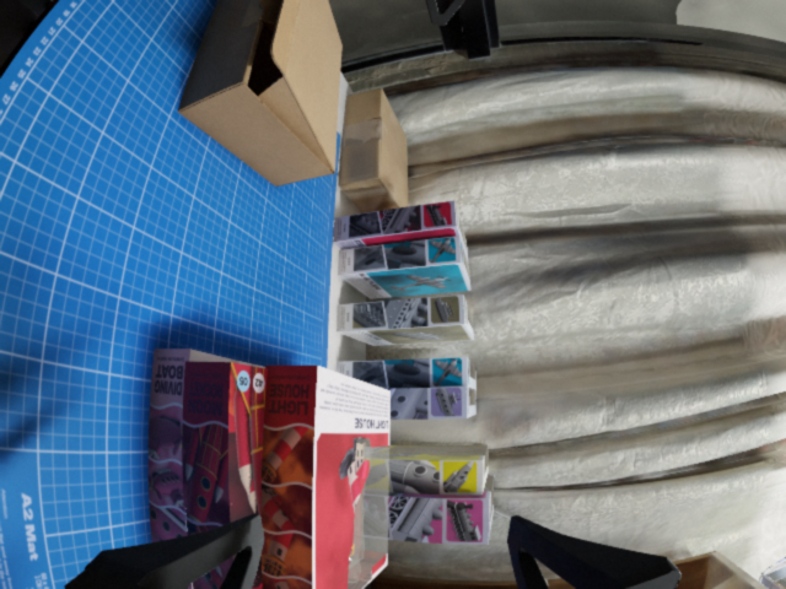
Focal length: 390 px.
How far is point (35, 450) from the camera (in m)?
0.130
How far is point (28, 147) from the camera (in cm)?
13.5
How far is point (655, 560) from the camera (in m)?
0.063
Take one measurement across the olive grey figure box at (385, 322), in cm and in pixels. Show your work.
Real span ≈ 19.6 cm
Edges: (336, 326), (472, 317)
Span in the image = √((472 − 336)² + (326 − 317)²) = 136 px
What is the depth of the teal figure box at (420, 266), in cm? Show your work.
Real span ≈ 19.0 cm
Edges: (337, 275), (467, 262)
Span in the image = √((467 − 337)² + (275 − 262)²) = 131 px
Distance from the camera = focal length × real span / span in the image = 390 × 19.0 / 131 = 56.6 cm
